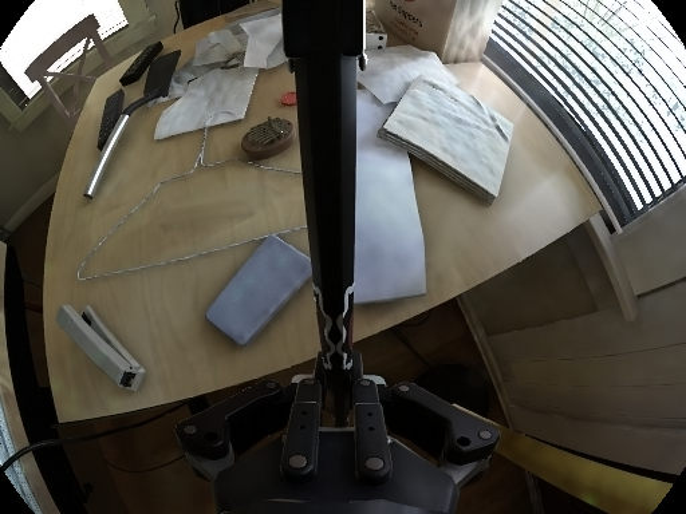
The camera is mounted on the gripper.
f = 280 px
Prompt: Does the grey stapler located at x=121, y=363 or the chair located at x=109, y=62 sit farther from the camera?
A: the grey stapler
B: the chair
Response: B

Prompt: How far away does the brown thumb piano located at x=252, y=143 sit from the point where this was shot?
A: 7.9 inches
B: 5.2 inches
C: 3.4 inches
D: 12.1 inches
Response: D

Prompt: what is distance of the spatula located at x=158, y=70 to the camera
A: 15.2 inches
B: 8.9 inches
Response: A

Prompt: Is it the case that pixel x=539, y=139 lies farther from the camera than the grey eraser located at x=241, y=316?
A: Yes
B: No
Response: A

